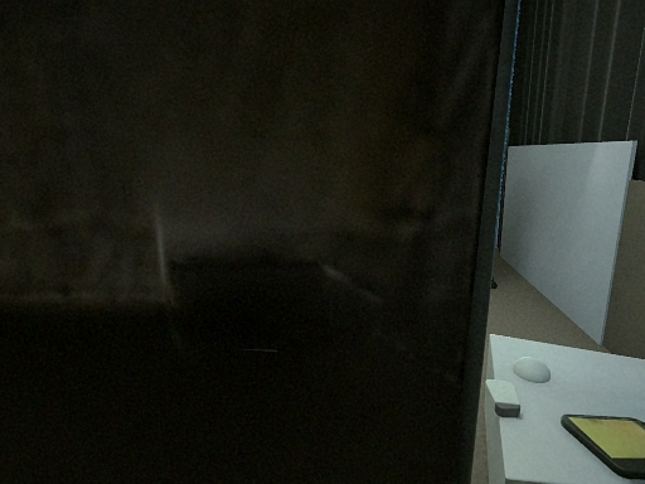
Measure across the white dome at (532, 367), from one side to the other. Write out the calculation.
Real size ≈ 7.4 cm
Edge pixels: (529, 381), (535, 358)
Size in pixels = √((535 − 529)² + (381 − 358)²) = 24 px
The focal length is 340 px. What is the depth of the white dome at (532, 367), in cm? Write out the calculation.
Distance = focal length × real size / size in pixels = 340 × 7.4 / 24 = 104.8 cm
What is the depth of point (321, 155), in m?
0.281
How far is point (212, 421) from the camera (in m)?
0.374
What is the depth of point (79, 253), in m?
0.343
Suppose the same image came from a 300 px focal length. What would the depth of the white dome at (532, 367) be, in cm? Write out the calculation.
Distance = focal length × real size / size in pixels = 300 × 7.4 / 24 = 92.5 cm
